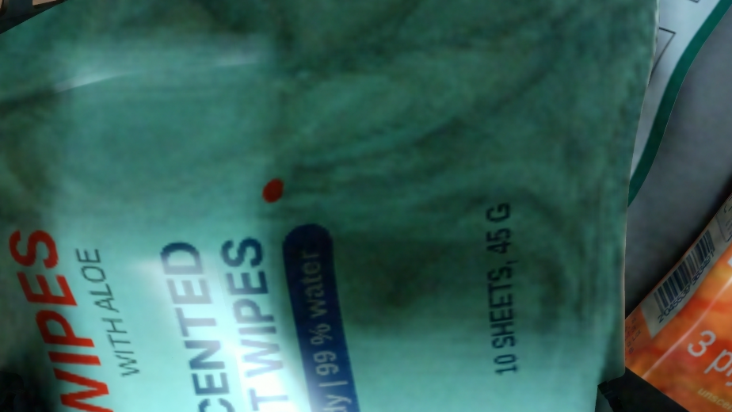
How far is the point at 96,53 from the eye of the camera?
0.082 m

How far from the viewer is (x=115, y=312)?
0.278ft

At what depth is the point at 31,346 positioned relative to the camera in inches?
3.57

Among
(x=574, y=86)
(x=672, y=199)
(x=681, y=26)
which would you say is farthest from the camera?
(x=672, y=199)

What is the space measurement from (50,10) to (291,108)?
2.4cm

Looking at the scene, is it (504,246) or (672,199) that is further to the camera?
(672,199)

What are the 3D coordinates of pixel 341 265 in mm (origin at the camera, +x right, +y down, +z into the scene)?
(-3, 6, 82)

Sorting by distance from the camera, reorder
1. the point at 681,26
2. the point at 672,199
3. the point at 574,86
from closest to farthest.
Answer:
the point at 574,86 → the point at 681,26 → the point at 672,199

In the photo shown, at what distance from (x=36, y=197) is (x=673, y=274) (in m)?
0.192

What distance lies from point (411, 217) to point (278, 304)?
0.016 meters

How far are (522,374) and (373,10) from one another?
4.1cm

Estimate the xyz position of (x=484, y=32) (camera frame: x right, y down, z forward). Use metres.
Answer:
(0.012, -0.017, 0.081)

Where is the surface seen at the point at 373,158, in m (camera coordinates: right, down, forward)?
(0.001, -0.005, 0.080)

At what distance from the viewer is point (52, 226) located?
8.3 cm

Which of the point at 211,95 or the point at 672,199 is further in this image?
the point at 672,199

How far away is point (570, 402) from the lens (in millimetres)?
89

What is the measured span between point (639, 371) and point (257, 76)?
17.7cm

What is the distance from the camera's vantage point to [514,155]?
0.080 m

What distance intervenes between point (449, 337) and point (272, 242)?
0.021 m

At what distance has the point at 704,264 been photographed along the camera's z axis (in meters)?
0.218

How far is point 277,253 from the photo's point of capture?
8.1 centimetres

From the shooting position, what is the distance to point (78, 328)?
0.285 feet

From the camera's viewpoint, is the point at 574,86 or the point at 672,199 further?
the point at 672,199
